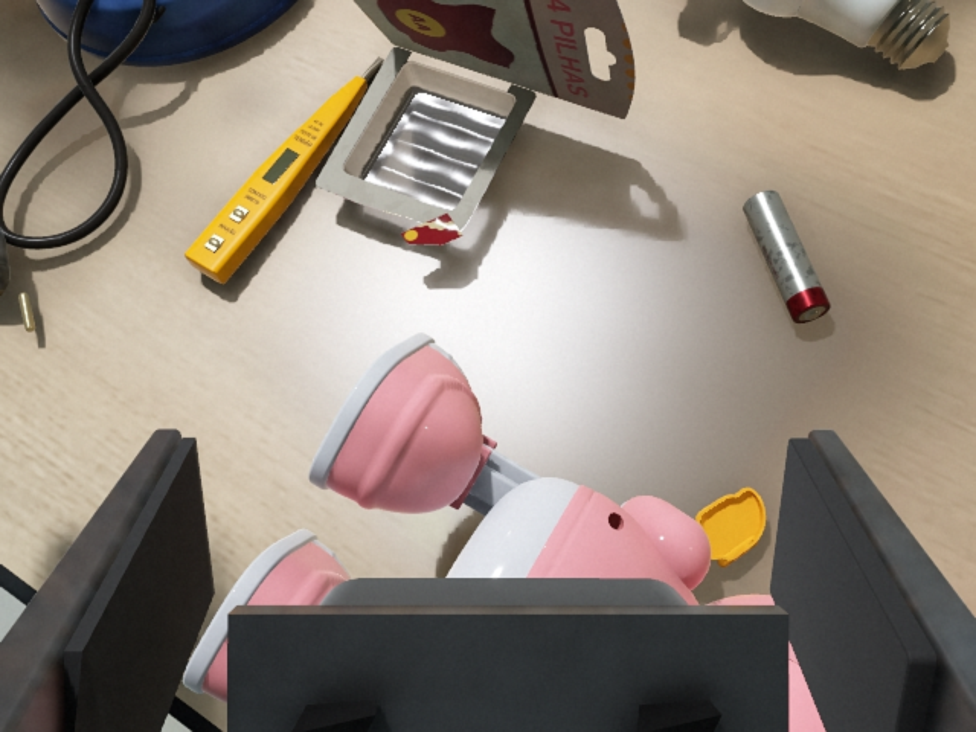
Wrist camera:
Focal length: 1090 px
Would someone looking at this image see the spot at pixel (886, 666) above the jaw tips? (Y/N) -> N
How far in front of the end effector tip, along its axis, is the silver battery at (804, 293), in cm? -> roughly 21.1 cm
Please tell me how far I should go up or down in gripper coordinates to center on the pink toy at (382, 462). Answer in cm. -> 4.1 cm down
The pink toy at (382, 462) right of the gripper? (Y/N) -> N
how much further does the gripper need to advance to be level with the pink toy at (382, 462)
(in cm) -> roughly 9.2 cm
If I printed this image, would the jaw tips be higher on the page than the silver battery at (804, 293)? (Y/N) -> N
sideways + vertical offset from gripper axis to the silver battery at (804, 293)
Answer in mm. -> 109 mm to the right, 40 mm down
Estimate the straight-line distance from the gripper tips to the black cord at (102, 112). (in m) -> roughly 0.352 m
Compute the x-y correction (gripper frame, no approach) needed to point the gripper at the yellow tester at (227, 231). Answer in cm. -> 10.4 cm to the left, 3.5 cm down
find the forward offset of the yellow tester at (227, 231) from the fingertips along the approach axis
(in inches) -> roughly 10.6 in
